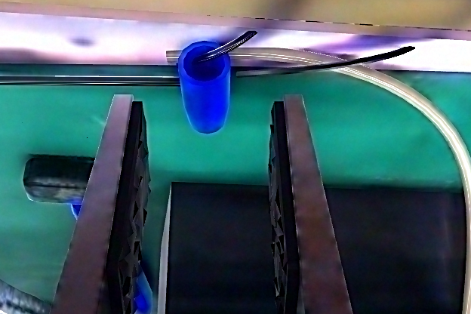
How far is the fingertip position from the surface at (360, 189)? Give it in inches. A rough figure will do. Return JSON.
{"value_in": 3}
Is the gripper's aim off the surface at (60, 73) by no more than 2 in? Return JSON.
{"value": true}
How far into the scene is the surface at (193, 171), counting from the camera? Give it in inches. A rough figure will do. Return JSON.
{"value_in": 9}
